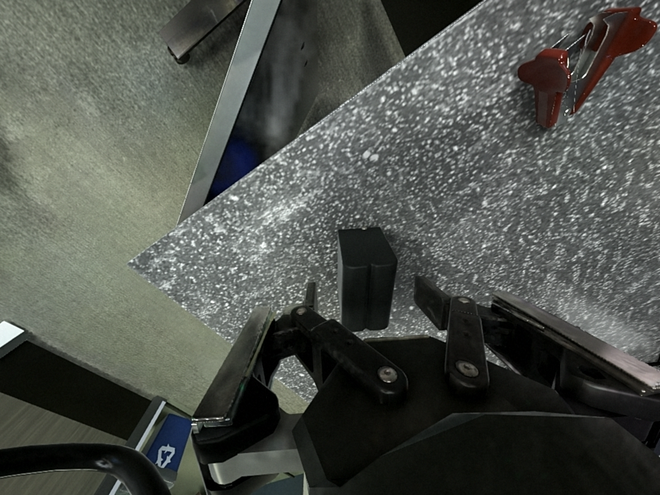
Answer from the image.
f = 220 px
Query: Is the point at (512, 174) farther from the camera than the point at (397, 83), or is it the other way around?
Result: the point at (512, 174)
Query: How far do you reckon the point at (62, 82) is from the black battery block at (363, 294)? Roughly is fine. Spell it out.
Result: one hundred thirty-nine centimetres
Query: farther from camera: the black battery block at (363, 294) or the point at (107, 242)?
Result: the point at (107, 242)
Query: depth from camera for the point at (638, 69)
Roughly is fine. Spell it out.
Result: sixteen centimetres
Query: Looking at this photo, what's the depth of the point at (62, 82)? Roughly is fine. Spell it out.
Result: eighty-one centimetres
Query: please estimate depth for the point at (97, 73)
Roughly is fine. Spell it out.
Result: eighty centimetres
